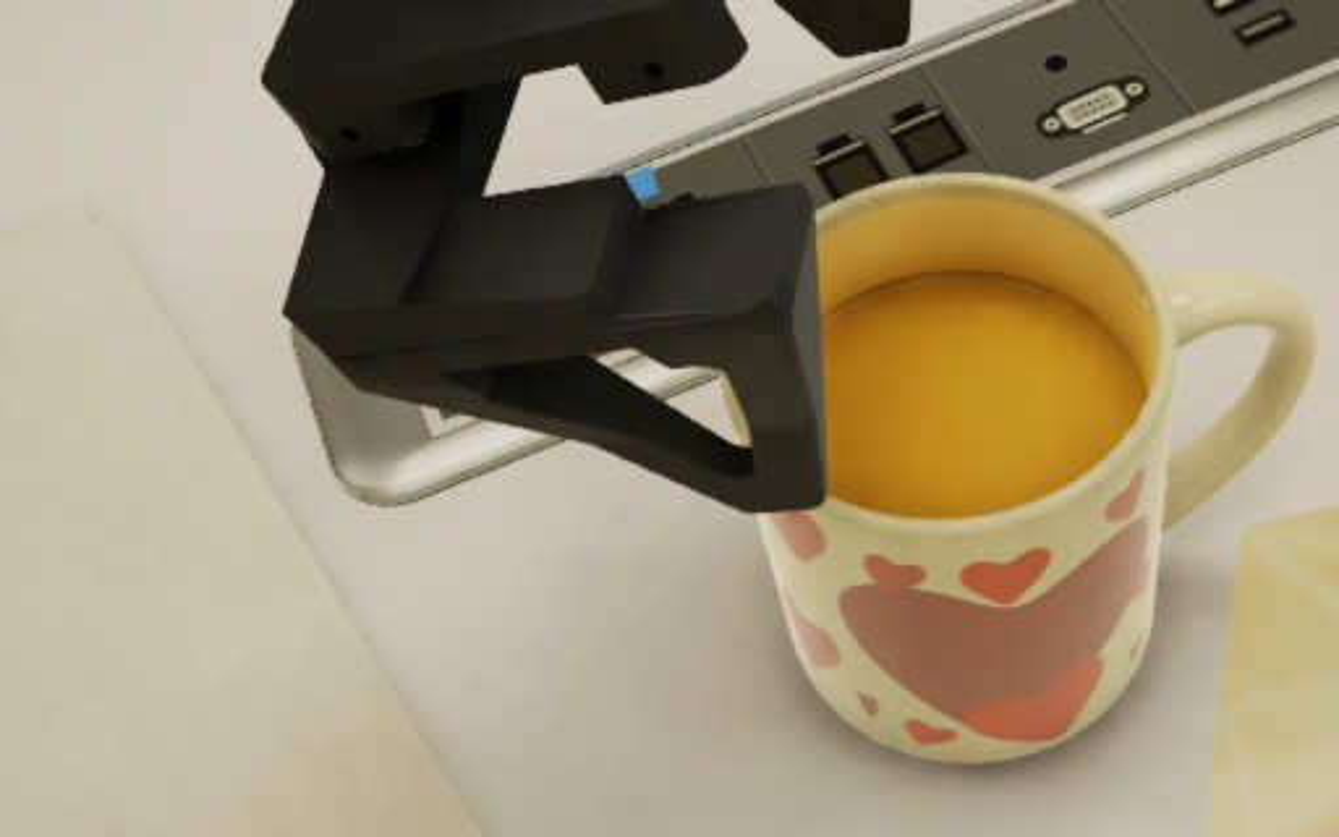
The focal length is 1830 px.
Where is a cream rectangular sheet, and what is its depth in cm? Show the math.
Position in the image: (223, 762)
Endpoints: (167, 798), (360, 690)
Apparent size = √((360 - 167)² + (798 - 690)²) = 221 px
True size ≈ 4.9 cm
Distance = focal length · true size / apparent size = 1830 · 4.9 / 221 = 40.6 cm
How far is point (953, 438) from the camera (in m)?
0.351
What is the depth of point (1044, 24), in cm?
50.4
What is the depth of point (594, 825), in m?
0.395
